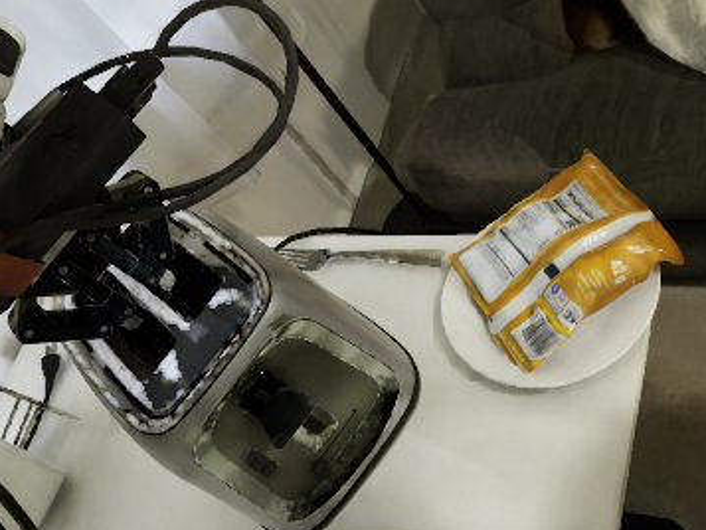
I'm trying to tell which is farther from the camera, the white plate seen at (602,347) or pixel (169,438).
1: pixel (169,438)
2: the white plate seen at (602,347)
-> 2
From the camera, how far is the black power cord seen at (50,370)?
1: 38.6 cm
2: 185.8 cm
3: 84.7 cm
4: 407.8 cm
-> 3
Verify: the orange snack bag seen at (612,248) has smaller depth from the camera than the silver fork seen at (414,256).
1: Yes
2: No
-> 1
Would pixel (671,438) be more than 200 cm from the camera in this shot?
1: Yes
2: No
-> 2
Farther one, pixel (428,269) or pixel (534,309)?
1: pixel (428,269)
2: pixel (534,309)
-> 1
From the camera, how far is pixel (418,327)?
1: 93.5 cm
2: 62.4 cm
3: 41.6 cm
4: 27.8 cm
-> 2
